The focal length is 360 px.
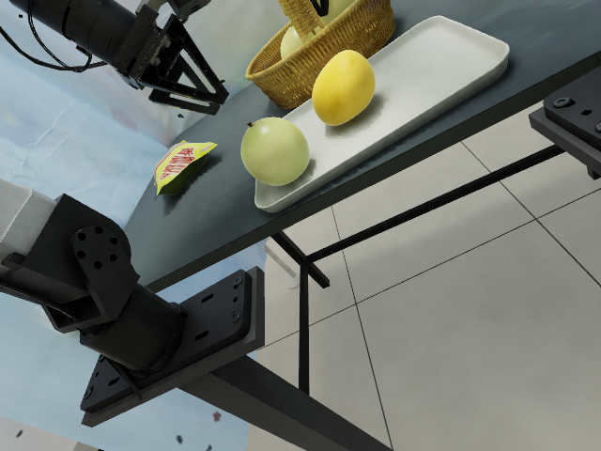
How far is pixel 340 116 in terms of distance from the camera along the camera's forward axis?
1.375 ft

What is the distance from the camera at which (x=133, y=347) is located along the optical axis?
0.949ft

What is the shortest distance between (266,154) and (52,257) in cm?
21.9

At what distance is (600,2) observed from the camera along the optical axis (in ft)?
1.064

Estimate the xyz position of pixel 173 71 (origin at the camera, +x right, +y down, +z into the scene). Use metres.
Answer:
(-0.154, -0.186, 0.432)

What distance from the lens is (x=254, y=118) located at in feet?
2.283

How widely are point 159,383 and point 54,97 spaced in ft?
2.186

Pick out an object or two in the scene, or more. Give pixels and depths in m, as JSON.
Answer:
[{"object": "yellow-orange fruit", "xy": [342, 78], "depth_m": 0.396}, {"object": "pale green pear", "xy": [278, 142], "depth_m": 0.387}, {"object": "yellow snack bag", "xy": [181, 161], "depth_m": 0.652}]

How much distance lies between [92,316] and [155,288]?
0.758 feet

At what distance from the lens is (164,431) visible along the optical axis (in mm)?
632

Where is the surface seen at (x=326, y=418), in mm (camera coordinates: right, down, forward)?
(34, 258, 477)

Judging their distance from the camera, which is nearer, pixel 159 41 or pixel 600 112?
pixel 600 112

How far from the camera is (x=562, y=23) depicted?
336 millimetres

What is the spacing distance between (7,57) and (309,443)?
0.832 meters

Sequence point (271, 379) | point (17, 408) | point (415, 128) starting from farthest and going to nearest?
point (17, 408), point (271, 379), point (415, 128)

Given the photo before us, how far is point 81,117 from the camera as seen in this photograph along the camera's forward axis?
74.5cm

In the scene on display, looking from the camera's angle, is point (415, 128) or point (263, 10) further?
point (263, 10)

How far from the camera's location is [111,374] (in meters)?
0.344
